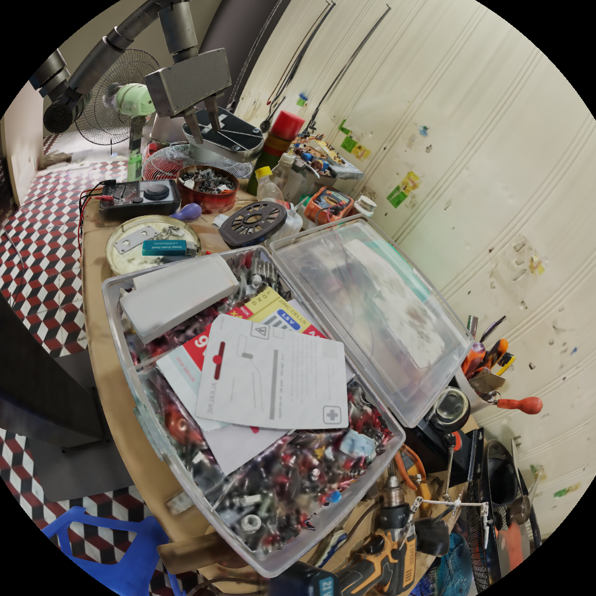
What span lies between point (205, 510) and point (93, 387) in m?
0.777

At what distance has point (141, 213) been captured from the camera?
13.68 inches

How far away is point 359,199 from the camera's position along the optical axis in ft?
1.632

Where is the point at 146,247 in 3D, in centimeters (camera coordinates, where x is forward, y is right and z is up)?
(28.5, -21.4, 7.1)

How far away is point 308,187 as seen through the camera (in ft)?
1.765

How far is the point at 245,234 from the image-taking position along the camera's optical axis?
15.43 inches

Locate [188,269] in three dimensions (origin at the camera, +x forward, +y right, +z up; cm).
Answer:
(17.1, -8.5, 2.2)

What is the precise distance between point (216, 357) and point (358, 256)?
215mm

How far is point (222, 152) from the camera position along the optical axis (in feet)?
1.551

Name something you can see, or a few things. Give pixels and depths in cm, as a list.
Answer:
- clear plastic box (420,353): 23.9 cm
- white card (305,379): 17.5 cm
- long brown bar (216,547): 10.8 cm
- purple screwdriver (194,210): 40.6 cm

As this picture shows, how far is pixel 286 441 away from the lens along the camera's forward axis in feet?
0.462

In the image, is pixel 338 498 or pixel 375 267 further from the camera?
pixel 375 267

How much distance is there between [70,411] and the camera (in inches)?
12.41

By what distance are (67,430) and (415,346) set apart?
0.684 m

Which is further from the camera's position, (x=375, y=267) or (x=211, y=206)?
(x=211, y=206)

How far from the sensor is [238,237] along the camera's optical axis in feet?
1.285

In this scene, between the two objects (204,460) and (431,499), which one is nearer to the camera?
(204,460)

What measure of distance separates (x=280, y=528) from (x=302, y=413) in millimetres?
92
